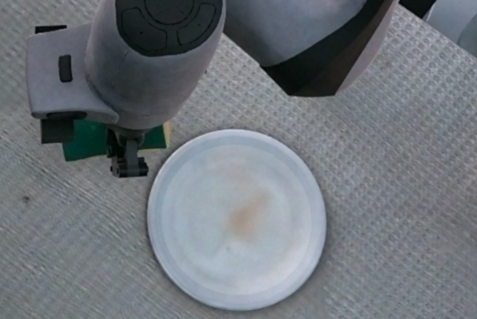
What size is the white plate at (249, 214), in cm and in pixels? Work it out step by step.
Actual size ≈ 17.7 cm
Edges: (236, 129), (236, 310)
Size in pixels = 310 - 129 = 181 px
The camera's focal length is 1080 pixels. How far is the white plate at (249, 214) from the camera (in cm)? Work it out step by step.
Depth = focal length × actual size / size in pixels = 1080 × 17.7 / 181 = 105.6 cm
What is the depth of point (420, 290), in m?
1.051
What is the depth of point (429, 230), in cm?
106.8
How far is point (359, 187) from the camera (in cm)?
107.8
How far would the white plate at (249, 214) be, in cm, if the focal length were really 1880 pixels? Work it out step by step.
Depth = focal length × actual size / size in pixels = 1880 × 17.7 / 181 = 183.8 cm
